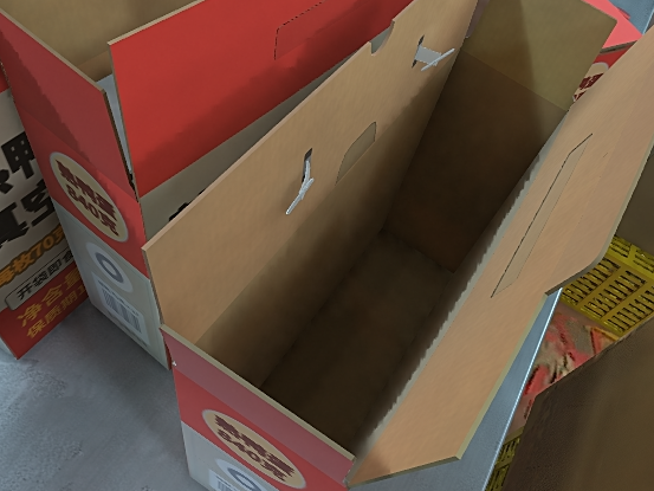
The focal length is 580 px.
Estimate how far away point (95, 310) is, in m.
0.458
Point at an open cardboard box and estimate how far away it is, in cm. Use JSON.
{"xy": [366, 250], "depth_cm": 54.6}
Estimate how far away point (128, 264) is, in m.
0.336
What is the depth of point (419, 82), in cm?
33.6
